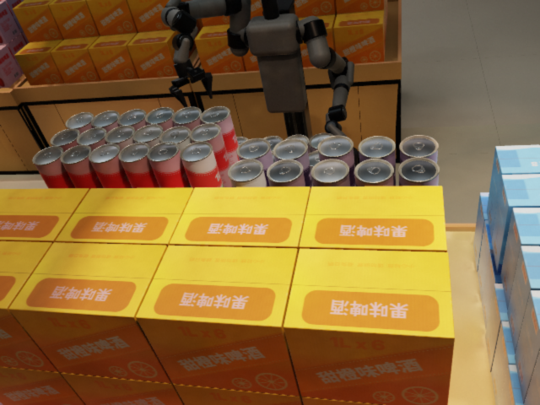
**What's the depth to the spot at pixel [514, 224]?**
1.16 m

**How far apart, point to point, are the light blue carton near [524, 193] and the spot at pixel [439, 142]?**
2.11 m

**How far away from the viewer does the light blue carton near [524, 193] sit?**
1.20 m

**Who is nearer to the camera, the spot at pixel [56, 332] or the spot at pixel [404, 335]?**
The spot at pixel [404, 335]

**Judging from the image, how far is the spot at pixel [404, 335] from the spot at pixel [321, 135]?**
0.91 m

